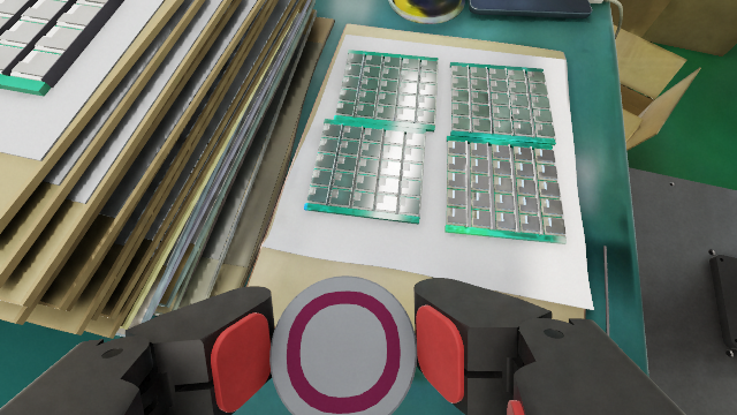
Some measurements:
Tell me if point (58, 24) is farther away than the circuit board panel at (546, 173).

nope

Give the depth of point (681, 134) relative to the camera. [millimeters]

1313 mm

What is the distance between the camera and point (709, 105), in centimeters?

137.6 cm

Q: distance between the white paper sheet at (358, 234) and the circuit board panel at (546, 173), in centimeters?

18.5 cm

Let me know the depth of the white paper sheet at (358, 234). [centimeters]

30.4 cm

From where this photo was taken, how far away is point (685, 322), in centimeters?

61.9 cm

